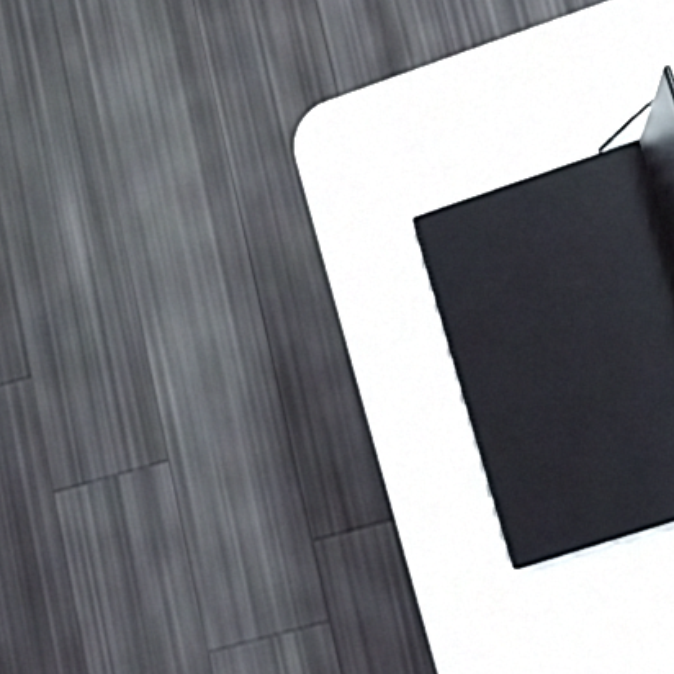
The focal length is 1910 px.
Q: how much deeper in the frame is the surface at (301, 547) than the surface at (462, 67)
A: 79 cm
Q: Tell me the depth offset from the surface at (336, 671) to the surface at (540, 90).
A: -79 cm
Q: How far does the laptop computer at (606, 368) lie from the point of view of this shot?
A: 194 cm
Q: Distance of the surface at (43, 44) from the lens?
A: 303 cm
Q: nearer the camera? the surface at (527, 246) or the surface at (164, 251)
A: The surface at (527, 246)
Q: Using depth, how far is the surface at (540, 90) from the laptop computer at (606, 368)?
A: 31 cm
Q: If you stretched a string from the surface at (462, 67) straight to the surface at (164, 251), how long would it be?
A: 99 cm
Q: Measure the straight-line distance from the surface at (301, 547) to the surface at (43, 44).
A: 89 cm
